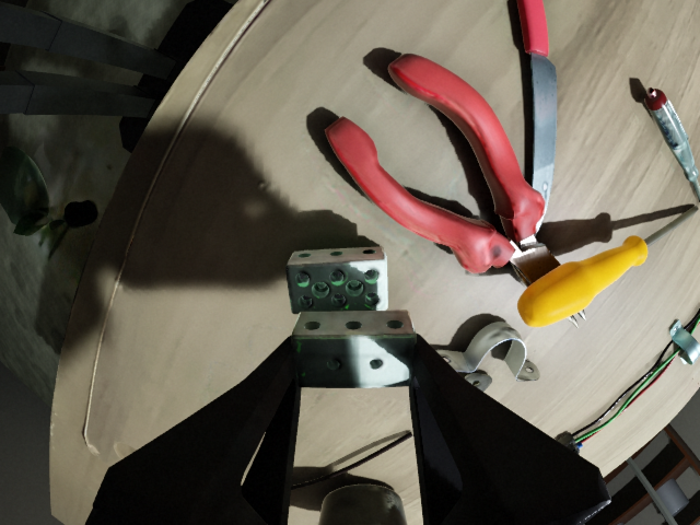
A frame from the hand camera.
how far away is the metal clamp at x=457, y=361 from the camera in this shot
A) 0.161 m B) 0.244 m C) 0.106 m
A) 0.161 m
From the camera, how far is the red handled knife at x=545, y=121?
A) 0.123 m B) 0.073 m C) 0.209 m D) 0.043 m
A) 0.123 m
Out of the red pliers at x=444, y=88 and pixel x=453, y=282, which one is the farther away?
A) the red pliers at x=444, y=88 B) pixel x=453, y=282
B) pixel x=453, y=282
